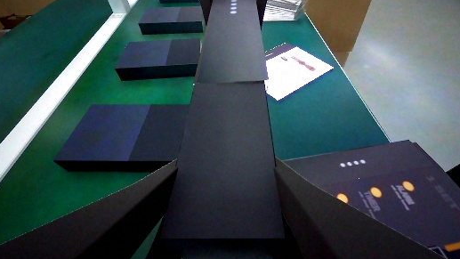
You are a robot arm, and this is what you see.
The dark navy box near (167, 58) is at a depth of 43.4 cm.
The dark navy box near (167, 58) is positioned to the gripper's left.
